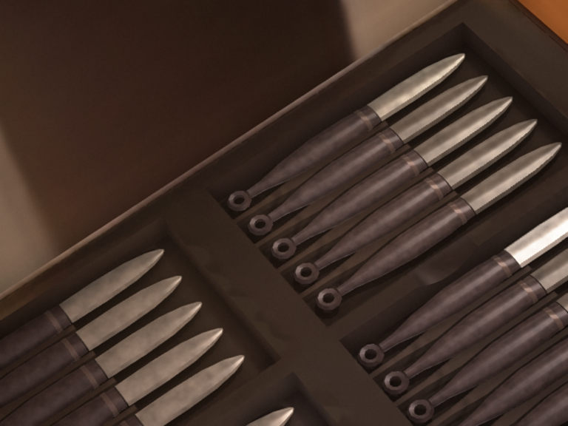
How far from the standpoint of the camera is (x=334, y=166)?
59.3 centimetres

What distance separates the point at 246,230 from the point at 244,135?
1.17 inches

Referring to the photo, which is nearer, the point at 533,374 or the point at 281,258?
the point at 533,374

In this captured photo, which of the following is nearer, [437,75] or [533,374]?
[533,374]

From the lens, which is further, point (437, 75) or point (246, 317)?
point (437, 75)

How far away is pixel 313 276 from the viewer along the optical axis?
0.573m

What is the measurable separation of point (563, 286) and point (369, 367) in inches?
2.34

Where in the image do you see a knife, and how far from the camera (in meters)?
(317, 191), 0.590 meters

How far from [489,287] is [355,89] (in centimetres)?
8.1

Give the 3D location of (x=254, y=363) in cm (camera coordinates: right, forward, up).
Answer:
(-0.8, 56.4, -4.3)

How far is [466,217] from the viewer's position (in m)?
0.577

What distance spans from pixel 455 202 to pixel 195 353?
3.45 inches

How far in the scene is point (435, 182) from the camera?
0.584m

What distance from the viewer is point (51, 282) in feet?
1.905

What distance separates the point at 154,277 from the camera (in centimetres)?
58.7

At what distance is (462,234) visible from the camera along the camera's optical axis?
22.75 inches

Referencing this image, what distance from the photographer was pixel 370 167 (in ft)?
1.947

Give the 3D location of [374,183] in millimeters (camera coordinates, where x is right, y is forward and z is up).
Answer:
(27, 587, 9)
